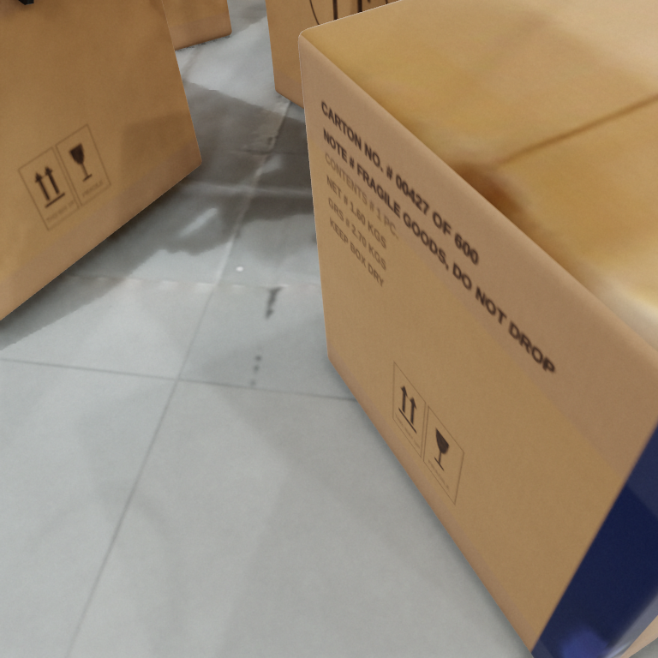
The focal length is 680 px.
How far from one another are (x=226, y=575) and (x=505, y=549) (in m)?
0.21

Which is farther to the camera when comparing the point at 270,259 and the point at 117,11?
the point at 270,259

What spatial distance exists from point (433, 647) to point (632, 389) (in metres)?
0.30

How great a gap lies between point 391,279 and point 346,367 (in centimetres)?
18.3

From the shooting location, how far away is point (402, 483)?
1.829ft

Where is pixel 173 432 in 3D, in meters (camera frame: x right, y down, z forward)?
(-0.137, 0.091, 0.603)

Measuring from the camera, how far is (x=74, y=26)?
0.60 metres

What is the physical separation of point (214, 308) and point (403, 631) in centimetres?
35.9

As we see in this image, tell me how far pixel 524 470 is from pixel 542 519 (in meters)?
0.03

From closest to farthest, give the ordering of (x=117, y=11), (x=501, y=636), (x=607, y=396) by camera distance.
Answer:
(x=607, y=396) < (x=501, y=636) < (x=117, y=11)

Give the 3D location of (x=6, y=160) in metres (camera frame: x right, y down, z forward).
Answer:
(-0.284, -0.148, 0.602)

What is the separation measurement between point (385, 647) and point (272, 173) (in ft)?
1.83

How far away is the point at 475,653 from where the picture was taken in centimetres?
47.1

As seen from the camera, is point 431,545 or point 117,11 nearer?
point 431,545

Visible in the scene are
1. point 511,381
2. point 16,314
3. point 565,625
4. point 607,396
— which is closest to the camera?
point 607,396

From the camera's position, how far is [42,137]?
0.62 metres

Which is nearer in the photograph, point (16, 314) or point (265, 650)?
point (265, 650)

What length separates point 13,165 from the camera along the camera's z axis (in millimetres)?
610

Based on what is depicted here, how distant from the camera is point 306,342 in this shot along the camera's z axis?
0.66 meters

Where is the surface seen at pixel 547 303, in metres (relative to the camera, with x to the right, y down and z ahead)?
(0.090, -0.010, 0.283)

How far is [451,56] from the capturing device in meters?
0.37

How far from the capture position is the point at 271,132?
2.943 ft

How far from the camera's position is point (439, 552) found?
51.9 cm
